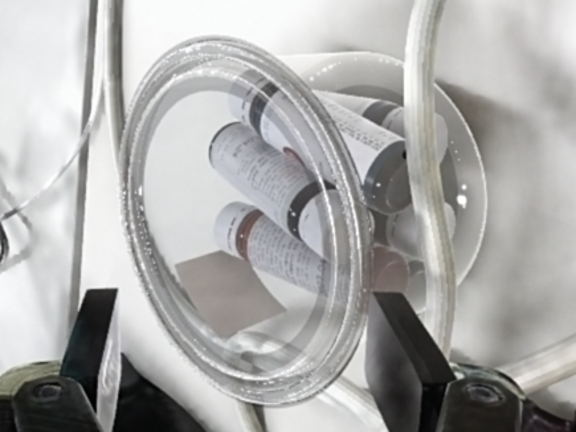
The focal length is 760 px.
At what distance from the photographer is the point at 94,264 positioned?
0.488 m

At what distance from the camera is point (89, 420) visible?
114 mm

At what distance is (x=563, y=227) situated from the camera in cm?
25.1

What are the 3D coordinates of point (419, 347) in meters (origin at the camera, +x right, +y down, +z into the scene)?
(0.024, 0.024, 0.149)

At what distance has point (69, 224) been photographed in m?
0.504

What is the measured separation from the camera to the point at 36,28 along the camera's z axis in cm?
48.4

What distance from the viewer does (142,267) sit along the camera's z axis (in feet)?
0.955

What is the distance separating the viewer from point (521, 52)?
0.811 ft

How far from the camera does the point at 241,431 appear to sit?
15.87 inches

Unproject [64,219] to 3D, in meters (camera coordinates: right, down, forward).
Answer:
(-0.155, 0.002, 0.508)

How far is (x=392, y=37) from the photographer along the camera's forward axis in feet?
0.920
